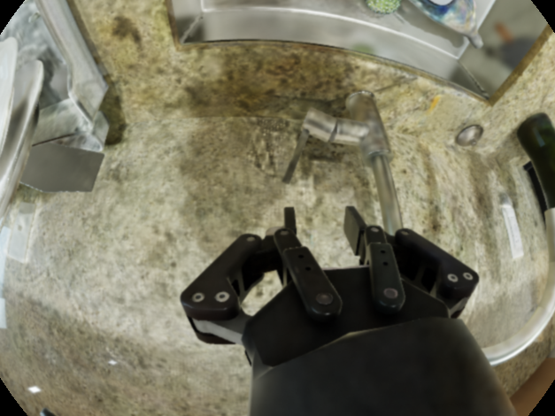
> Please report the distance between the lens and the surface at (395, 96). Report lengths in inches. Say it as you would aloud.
Eleven inches.
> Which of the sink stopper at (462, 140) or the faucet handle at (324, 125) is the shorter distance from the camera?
The faucet handle.
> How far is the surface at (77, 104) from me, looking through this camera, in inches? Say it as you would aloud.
Six inches.
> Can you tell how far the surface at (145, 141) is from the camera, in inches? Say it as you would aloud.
Twelve inches.
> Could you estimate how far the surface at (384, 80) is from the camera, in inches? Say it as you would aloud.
Ten inches.
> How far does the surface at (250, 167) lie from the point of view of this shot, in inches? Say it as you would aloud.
Twelve inches.
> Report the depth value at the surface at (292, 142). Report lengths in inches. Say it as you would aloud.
Thirteen inches.
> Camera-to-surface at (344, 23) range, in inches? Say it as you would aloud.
Eleven inches.
